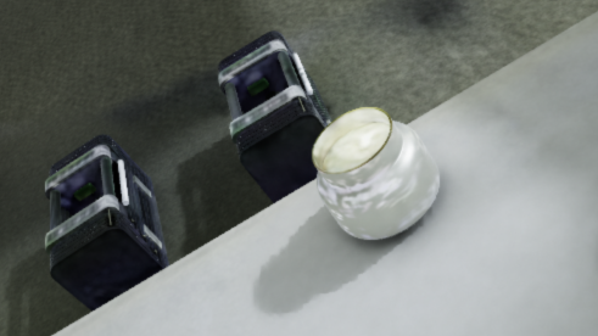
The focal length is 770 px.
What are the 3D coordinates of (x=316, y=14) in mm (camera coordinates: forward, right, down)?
(1736, 39, -347)

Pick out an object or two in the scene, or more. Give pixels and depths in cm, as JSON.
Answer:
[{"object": "black boxy equipment", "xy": [91, 219], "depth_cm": 128.5}, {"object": "candle jar", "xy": [365, 155], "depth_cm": 51.6}]

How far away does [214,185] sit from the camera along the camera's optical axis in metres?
1.478

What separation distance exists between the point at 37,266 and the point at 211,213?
426 mm

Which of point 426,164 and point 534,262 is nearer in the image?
point 534,262

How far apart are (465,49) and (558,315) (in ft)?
3.321

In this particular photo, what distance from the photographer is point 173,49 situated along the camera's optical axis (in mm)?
1981

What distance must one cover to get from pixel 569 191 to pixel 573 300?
0.079 meters

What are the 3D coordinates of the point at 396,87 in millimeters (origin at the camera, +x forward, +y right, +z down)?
(1399, 178, -148)

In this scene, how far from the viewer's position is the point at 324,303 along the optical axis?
509 mm

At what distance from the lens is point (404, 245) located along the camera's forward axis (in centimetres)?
50.7

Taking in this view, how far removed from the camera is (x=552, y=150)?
19.57 inches

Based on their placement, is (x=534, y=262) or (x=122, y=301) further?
(x=122, y=301)

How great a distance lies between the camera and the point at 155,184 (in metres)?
1.587

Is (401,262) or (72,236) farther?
(72,236)

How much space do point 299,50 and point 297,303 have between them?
1193 millimetres

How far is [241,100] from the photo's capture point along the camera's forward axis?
4.611ft

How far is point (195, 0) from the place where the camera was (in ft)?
6.969
